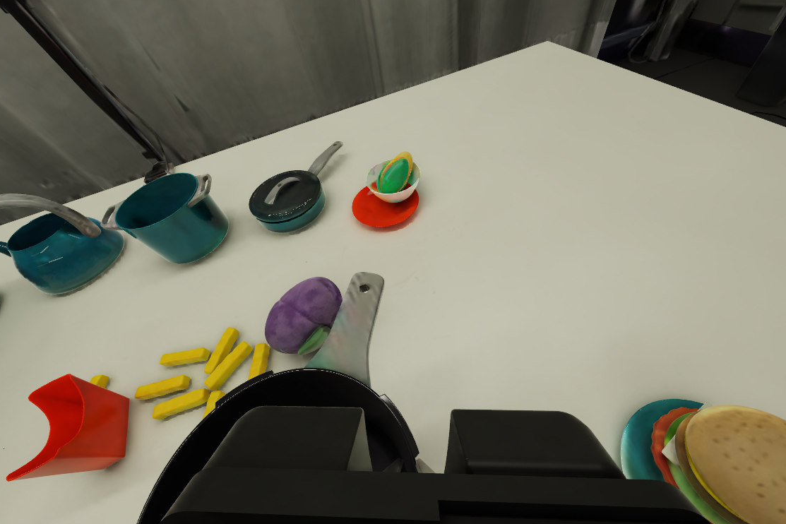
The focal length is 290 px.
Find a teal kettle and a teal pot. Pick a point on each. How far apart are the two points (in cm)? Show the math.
Teal kettle: pixel (61, 260), depth ~ 40.6 cm
Teal pot: pixel (162, 214), depth ~ 45.2 cm
Offset in the image plane ~ 12.6 cm
Depth offset = 45.2 - 40.6 = 4.6 cm
Distance = sqrt(offset in the image plane**2 + depth offset**2) = sqrt(12.6**2 + 4.6**2) = 13.4 cm
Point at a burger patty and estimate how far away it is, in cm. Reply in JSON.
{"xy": [679, 444], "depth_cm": 18.6}
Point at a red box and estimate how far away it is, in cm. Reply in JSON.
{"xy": [83, 441], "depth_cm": 24.5}
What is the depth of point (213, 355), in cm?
31.4
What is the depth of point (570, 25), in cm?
105.3
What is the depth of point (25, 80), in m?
0.583
